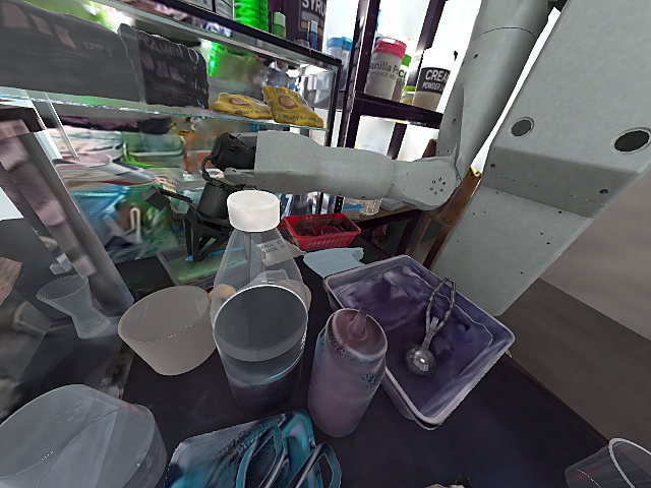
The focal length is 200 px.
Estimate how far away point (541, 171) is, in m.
0.338
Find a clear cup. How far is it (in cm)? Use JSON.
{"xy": [157, 461], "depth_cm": 18.0}
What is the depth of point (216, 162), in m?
0.359
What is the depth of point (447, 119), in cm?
45.7
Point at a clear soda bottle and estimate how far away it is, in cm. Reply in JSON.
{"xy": [262, 307], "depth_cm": 14.9}
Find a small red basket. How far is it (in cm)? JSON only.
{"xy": [326, 219], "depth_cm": 62.7}
